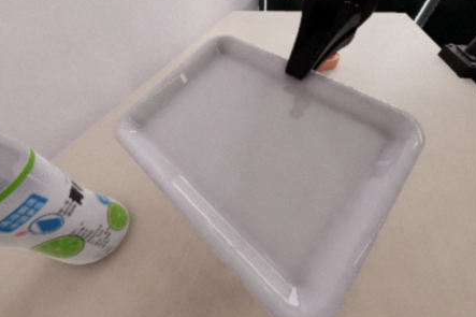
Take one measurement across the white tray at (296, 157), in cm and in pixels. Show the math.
Actual size ~ 26.0 cm
Edge pixels: (129, 106), (376, 235)
Size in pixels = sqrt((376 - 129)**2 + (235 - 106)**2) = 279 px
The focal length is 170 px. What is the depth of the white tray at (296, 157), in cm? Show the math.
Depth = focal length * actual size / size in pixels = 170 * 26.0 / 279 = 15.8 cm
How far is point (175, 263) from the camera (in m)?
0.189
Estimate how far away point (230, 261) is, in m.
0.122
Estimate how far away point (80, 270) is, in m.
0.190
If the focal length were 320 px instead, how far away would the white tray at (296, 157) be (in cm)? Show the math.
Depth = focal length * actual size / size in pixels = 320 * 26.0 / 279 = 29.8 cm
